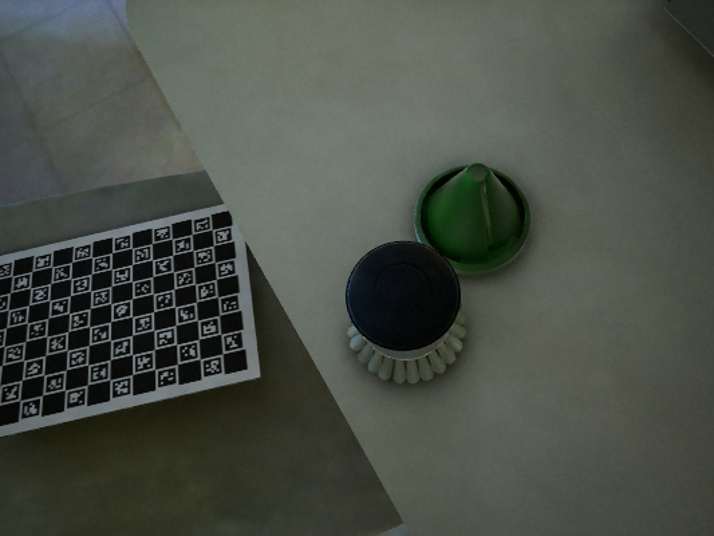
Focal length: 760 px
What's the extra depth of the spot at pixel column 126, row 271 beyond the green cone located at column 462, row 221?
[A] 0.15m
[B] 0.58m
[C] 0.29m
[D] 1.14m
C
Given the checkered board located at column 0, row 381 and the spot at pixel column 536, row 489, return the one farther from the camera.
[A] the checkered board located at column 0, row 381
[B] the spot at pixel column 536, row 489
A
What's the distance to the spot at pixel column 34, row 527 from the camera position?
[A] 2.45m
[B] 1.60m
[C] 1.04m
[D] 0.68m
D
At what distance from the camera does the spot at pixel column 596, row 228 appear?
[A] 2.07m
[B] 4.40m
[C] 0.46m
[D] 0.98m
C
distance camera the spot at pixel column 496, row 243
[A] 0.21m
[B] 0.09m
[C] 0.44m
C
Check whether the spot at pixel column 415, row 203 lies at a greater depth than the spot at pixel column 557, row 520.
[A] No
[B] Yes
B
